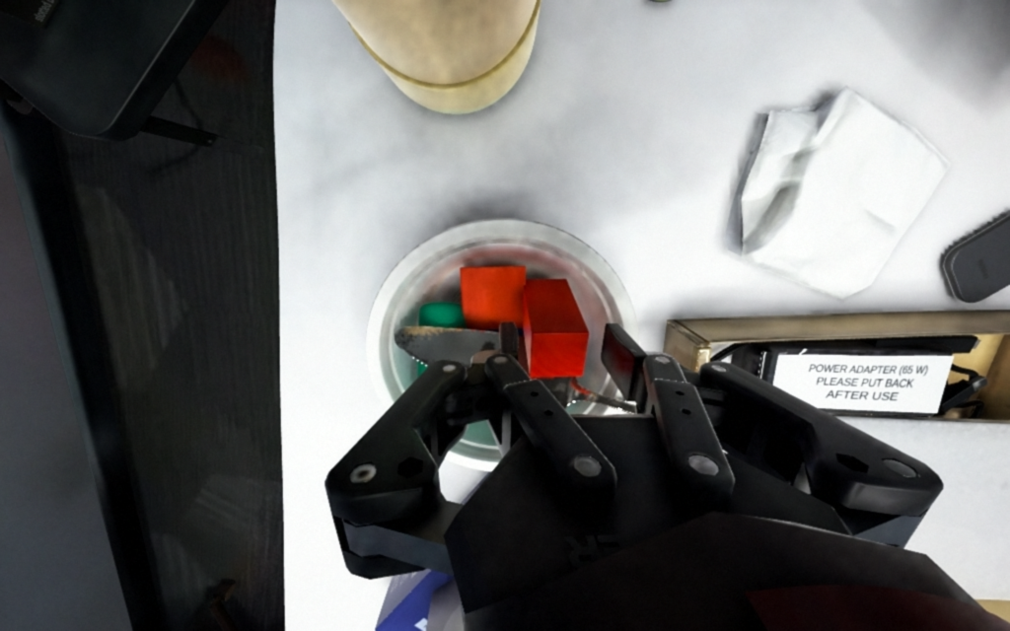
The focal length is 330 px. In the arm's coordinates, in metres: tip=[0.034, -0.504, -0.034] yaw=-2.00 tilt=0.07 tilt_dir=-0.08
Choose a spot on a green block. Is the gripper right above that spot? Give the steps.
Green block: pixel (444, 315)
Where the gripper would land: (544, 308)
Error right in the image ≈ -0.063 m
Error up in the image ≈ 0.002 m
Image right, in the arm's axes = (cos(yaw), sin(yaw)) = (cos(-2.00), sin(-2.00)) = (-0.416, -0.909)
Image up, in the arm's axes = (-sin(yaw), cos(yaw)) = (0.909, -0.416)
Move = error right × image right + error up × image up = -0.063 × (-0.416, -0.909) + 0.002 × (0.909, -0.416) = (0.028, 0.056) m
Target = tip + move = (0.034, -0.504) + (0.028, 0.056) = (0.062, -0.448) m
Length of the move = √(0.028² + 0.056²) = 0.063 m
Lined up (within 0.02 m)? 0.063 ≥ 0.02, so no
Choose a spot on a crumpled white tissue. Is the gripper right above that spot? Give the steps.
Crumpled white tissue: pixel (816, 209)
Where the gripper would land: (544, 308)
Error right in the image ≈ 0.165 m
Error up in the image ≈ 0.065 m
Image right, in the arm's axes = (cos(yaw), sin(yaw)) = (cos(-2.00), sin(-2.00)) = (-0.416, -0.909)
Image up, in the arm's axes = (-sin(yaw), cos(yaw)) = (0.909, -0.416)
Move = error right × image right + error up × image up = 0.165 × (-0.416, -0.909) + 0.065 × (0.909, -0.416) = (-0.010, -0.177) m
Target = tip + move = (0.034, -0.504) + (-0.010, -0.177) = (0.024, -0.681) m
Length of the move = √((-0.010)² + (-0.177)²) = 0.177 m
Lined up (within 0.02 m)? 0.177 ≥ 0.02, so no
